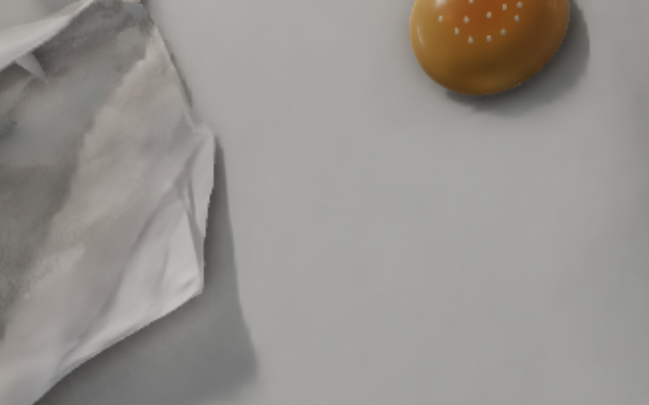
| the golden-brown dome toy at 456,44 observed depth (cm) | 44.0 |
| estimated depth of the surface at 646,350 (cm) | 38.3 |
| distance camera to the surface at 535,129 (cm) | 43.1 |
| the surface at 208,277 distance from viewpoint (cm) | 47.2 |
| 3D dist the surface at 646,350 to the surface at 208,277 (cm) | 19.5 |
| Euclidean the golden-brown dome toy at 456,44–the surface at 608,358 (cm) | 14.8 |
